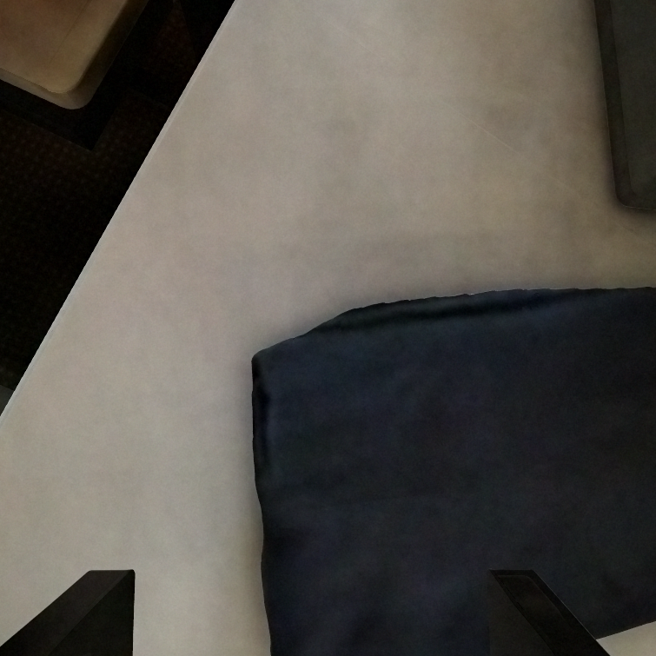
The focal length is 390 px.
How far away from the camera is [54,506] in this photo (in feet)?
0.49

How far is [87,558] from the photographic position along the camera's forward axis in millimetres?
150

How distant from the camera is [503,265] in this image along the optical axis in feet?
0.59

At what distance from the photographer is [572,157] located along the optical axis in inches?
7.45

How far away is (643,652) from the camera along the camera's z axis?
6.88 inches

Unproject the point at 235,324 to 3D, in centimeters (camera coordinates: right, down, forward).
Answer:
(-3.8, -0.1, 16.3)

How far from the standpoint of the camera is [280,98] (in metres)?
0.17

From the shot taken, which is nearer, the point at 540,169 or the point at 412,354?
the point at 412,354

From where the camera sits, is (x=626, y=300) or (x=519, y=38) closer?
(x=626, y=300)

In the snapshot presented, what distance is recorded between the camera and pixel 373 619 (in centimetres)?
12.4

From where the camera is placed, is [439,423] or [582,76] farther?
[582,76]

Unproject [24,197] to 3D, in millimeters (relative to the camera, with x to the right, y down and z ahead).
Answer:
(-797, -343, 1029)

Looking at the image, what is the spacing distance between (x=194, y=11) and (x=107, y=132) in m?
0.59

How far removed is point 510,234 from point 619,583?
0.471 feet

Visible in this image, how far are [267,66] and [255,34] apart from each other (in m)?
0.02

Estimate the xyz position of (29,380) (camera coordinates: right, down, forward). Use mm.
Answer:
(-116, 20, 152)

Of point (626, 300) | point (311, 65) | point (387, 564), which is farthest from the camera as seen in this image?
point (311, 65)

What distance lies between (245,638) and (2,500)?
0.352 feet

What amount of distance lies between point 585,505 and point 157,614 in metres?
0.17

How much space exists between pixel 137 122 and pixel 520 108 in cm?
118.0

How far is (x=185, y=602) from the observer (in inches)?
6.03

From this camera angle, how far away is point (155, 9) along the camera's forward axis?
0.93 metres

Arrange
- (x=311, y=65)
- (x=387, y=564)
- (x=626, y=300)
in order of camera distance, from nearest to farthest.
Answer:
(x=387, y=564), (x=626, y=300), (x=311, y=65)
